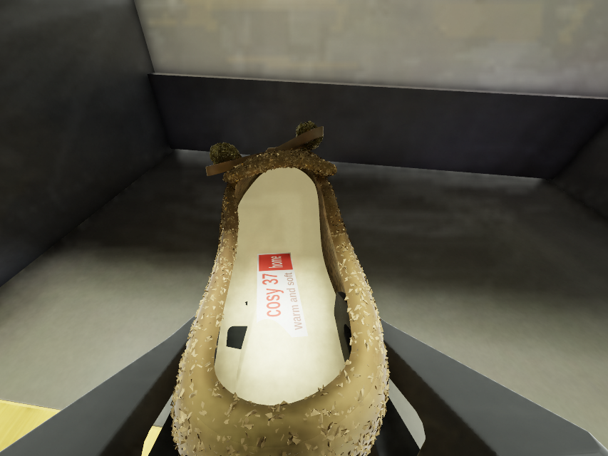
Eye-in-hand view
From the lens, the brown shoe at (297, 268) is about 15.1 cm away.
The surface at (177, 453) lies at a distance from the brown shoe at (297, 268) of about 10.1 cm.
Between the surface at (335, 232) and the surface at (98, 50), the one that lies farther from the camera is the surface at (98, 50).
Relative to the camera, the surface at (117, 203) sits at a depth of 20.9 cm.
